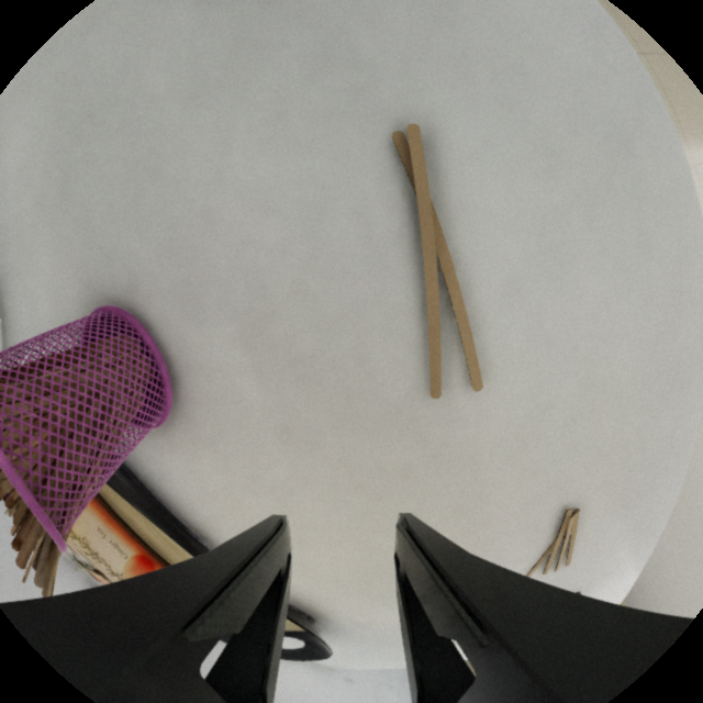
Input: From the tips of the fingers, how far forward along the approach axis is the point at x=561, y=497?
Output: 6.6 cm
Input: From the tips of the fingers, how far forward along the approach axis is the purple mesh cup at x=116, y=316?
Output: 5.7 cm
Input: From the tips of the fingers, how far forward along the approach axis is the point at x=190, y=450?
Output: 8.3 cm
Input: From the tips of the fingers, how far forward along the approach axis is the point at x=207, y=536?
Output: 11.5 cm
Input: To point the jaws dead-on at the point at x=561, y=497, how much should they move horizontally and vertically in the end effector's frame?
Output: Right 13.9 cm, then down 4.7 cm
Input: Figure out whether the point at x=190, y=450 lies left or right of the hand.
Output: Left
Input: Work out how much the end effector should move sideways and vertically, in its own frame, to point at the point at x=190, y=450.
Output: Left 9.7 cm, then down 1.5 cm
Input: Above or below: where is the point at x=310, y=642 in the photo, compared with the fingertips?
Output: Below
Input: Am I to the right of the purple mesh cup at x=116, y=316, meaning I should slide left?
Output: Yep
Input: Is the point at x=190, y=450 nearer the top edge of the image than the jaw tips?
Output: Yep
